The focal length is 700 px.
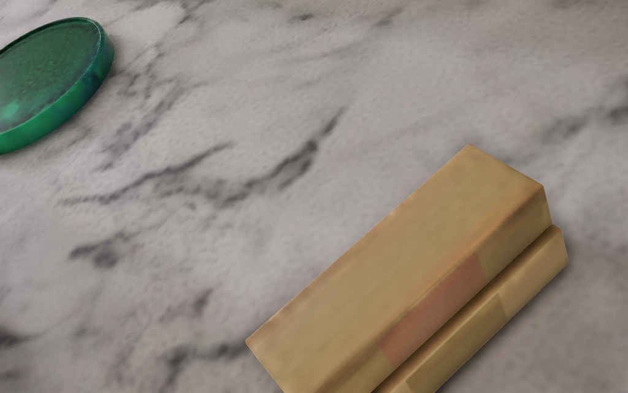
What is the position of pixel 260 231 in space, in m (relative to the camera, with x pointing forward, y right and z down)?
(0.227, -0.017, 0.011)

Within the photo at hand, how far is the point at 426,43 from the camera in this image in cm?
25.6

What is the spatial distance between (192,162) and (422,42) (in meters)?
0.097

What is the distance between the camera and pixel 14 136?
316mm

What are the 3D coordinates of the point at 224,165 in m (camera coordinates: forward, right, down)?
(0.257, -0.033, -0.011)

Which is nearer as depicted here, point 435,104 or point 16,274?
point 435,104

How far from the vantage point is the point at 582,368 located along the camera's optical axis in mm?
159

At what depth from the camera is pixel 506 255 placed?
162 mm

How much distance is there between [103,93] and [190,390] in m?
0.177

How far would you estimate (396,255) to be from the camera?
0.528 feet

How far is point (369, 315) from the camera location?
0.153 meters

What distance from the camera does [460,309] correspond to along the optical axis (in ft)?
0.534

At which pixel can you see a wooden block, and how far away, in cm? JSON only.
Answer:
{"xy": [449, 345], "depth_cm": 16.2}

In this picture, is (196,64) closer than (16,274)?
No

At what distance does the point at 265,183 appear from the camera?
24.2 cm

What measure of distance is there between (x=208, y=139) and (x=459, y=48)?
101 mm

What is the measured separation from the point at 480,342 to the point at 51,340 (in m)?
0.144

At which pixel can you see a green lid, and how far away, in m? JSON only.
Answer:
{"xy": [35, 73], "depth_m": 0.345}

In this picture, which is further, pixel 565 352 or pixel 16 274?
pixel 16 274
